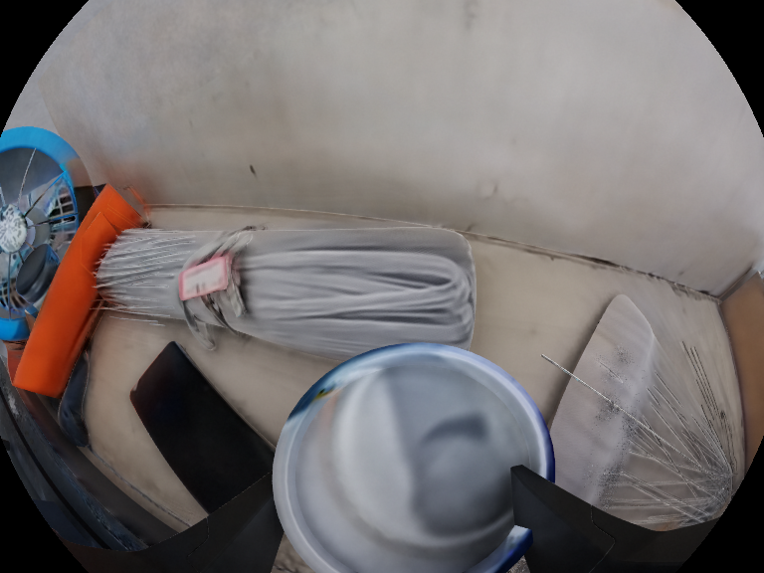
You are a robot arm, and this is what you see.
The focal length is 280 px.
how far do the fingers have to go forward to get to the black phone @ (213, 463)
Reply in plain English.
Around 56 millimeters to go.
Q: in the gripper frame, how should the end effector translate to align with the black phone @ (213, 463)? Reply in plain English.
118 millimeters left and 62 millimeters down.
